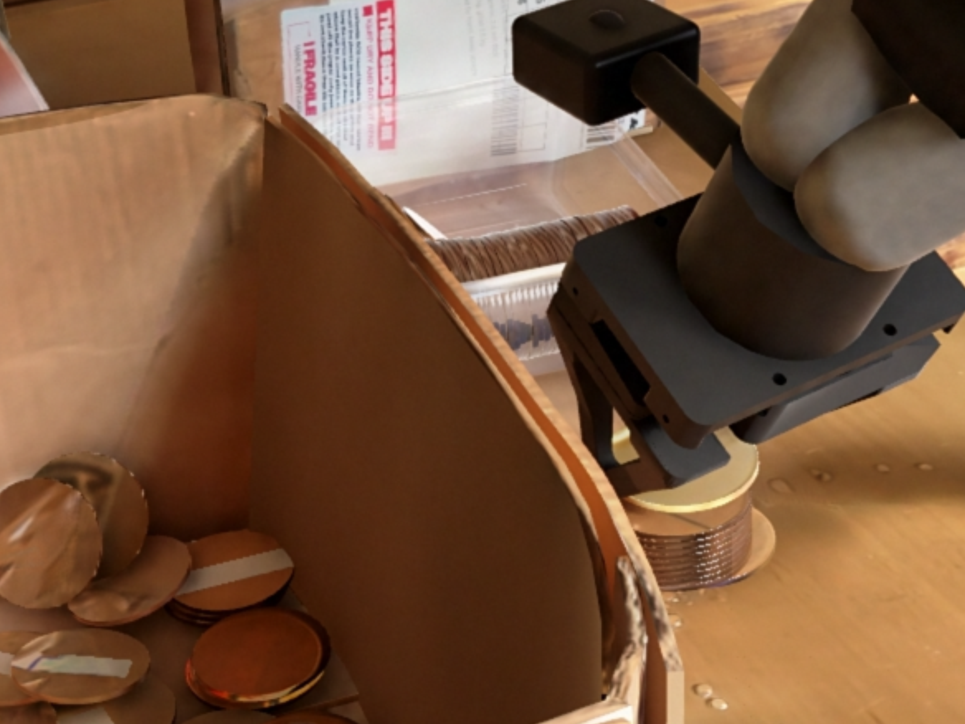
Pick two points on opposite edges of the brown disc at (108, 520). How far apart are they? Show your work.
Real span: about 4.8 cm
Endpoints: (71, 452), (131, 561)
Span in the image = sqrt((131 - 71)^2 + (561 - 452)^2) = 124 px
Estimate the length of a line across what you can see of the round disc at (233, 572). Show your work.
Real span: about 4.0 cm
Endpoints: (190, 572), (293, 572)
Span in the image = 293 - 190 = 103 px
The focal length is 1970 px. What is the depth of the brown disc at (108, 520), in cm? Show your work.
Depth = focal length * real span / span in the image = 1970 * 4.8 / 124 = 76.3 cm
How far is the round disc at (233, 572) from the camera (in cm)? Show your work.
Depth = focal length * real span / span in the image = 1970 * 4.0 / 103 = 76.5 cm
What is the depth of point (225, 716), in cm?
68.2
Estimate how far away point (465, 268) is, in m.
0.735
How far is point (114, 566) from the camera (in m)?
0.753
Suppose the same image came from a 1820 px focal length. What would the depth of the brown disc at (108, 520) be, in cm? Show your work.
Depth = focal length * real span / span in the image = 1820 * 4.8 / 124 = 70.5 cm
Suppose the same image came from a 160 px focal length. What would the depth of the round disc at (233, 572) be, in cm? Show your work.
Depth = focal length * real span / span in the image = 160 * 4.0 / 103 = 6.2 cm
